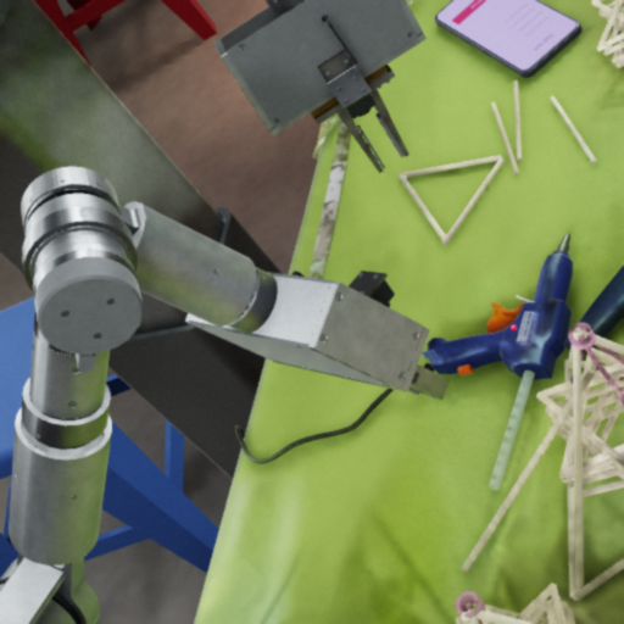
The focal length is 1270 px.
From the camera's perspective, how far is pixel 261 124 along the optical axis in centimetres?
270.6

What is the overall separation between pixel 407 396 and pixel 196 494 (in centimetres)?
121.6

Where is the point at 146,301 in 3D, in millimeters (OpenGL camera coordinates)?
(-165, 10, -1266)

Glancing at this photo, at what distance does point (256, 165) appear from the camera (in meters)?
2.634

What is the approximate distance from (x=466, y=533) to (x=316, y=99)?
1.239 feet

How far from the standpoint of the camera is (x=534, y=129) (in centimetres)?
112.8

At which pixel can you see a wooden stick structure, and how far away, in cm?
(585, 434), 81.9 cm

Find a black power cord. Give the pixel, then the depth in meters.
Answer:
(245, 450), 1.060 meters

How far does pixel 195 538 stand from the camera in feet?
6.273

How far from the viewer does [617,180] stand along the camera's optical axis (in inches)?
41.16

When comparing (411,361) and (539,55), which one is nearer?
(411,361)

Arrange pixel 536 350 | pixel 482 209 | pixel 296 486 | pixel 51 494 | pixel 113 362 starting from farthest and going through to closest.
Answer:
pixel 113 362, pixel 482 209, pixel 296 486, pixel 536 350, pixel 51 494

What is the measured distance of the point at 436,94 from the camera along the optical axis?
1.218 metres

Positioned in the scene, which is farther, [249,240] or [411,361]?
[249,240]

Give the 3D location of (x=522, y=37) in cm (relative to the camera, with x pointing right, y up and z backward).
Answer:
(19.7, 25.8, -119.2)

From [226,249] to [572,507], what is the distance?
30.9 centimetres

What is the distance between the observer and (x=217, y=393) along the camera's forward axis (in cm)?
137.5

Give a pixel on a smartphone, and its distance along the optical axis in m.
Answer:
(540, 35), 1.181 m

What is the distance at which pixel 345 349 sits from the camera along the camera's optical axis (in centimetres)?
77.3

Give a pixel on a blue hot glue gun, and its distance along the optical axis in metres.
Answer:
(531, 329), 0.966 metres

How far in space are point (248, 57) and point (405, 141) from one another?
22.5cm
